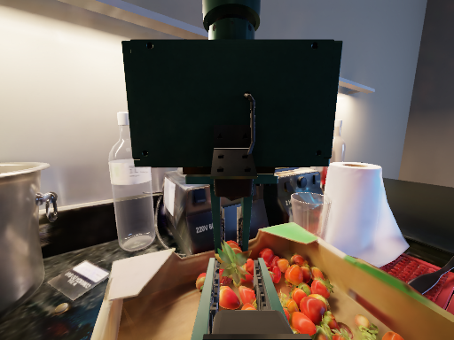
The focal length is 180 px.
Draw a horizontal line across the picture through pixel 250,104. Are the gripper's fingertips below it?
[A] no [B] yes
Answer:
[B] yes
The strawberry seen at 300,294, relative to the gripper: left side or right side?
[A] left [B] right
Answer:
[B] right
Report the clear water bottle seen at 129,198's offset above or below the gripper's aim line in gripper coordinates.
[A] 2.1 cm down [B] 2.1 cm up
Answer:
[A] 2.1 cm down
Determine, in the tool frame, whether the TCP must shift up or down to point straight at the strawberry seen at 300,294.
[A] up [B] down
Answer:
[B] down
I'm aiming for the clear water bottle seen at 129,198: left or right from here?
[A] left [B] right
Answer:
[A] left
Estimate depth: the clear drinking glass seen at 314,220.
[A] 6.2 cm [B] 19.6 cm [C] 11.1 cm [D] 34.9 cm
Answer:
[D] 34.9 cm
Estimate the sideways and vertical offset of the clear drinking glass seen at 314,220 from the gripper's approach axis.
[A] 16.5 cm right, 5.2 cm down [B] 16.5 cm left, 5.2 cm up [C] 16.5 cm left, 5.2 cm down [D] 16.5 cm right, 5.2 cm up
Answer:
[A] 16.5 cm right, 5.2 cm down
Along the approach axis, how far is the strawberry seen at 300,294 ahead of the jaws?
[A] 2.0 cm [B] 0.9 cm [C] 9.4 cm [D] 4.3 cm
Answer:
[C] 9.4 cm
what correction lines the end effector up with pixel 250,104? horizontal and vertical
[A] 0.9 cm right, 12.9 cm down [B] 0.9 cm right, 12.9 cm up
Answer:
[B] 0.9 cm right, 12.9 cm up
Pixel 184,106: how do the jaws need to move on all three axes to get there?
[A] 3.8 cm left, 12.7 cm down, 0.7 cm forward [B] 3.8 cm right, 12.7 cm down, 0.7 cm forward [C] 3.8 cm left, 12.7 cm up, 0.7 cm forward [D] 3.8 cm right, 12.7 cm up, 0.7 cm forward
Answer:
[C] 3.8 cm left, 12.7 cm up, 0.7 cm forward
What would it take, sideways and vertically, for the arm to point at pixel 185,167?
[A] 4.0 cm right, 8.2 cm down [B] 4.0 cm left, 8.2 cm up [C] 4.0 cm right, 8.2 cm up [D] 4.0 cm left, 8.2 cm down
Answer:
[B] 4.0 cm left, 8.2 cm up
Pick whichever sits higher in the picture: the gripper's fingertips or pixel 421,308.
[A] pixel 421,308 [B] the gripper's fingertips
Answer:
[B] the gripper's fingertips
